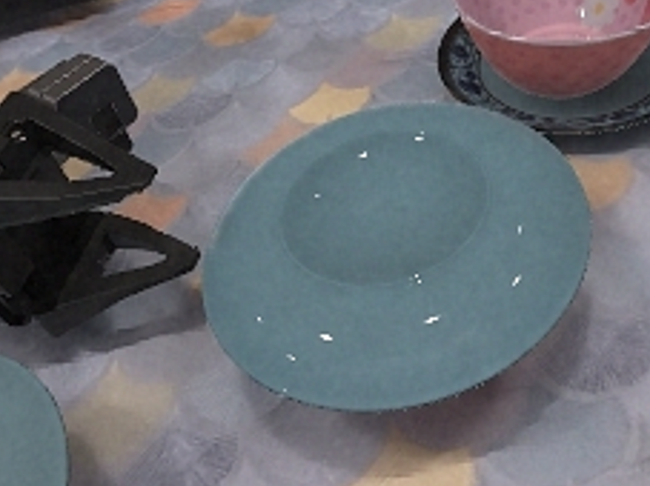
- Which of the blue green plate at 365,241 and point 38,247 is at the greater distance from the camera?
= point 38,247
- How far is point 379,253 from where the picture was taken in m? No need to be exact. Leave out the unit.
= 0.28
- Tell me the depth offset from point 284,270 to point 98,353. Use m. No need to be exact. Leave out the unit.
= 0.09
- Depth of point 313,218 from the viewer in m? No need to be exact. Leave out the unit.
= 0.30
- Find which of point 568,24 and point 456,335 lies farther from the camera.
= point 568,24
